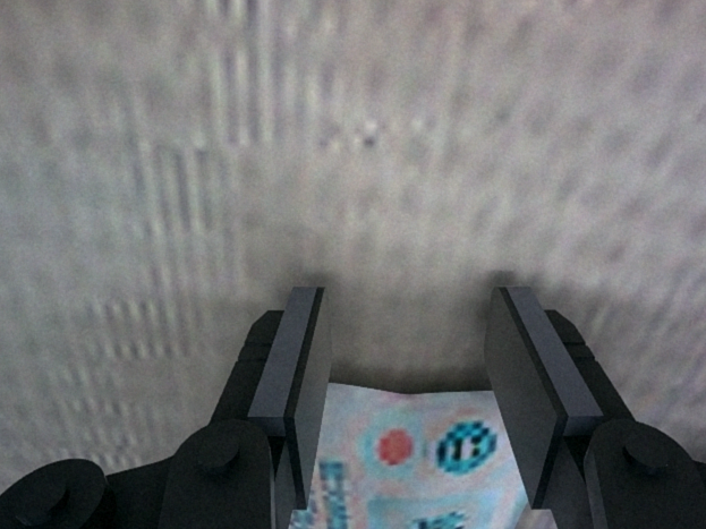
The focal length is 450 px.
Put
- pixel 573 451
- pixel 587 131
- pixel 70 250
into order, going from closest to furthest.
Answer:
pixel 573 451 < pixel 587 131 < pixel 70 250

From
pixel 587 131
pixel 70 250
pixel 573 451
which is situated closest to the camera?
pixel 573 451

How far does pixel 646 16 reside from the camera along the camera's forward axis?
0.073 m

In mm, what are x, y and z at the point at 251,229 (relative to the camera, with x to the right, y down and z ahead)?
(-22, -8, 97)

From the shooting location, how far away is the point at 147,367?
0.391ft

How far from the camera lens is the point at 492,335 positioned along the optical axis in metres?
0.095

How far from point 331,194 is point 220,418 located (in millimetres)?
47

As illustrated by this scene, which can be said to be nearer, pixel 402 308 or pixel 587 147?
pixel 587 147

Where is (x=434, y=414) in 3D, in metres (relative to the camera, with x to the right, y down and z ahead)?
(0.021, 0.039, 0.114)

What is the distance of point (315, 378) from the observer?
82mm

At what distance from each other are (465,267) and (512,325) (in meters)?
0.021

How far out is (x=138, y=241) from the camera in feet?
0.330

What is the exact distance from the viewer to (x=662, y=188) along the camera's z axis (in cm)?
8.7

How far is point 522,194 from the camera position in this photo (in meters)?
0.090

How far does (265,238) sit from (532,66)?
0.204 ft

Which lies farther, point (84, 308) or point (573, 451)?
point (84, 308)

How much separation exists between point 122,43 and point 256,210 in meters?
0.037

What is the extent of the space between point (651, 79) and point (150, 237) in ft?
0.340

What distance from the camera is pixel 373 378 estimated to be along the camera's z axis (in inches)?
4.62

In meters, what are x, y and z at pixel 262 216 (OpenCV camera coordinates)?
(-0.019, -0.010, 0.096)

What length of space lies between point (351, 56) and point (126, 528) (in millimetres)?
77

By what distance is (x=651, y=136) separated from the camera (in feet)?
0.270

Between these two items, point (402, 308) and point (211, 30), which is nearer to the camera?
point (211, 30)
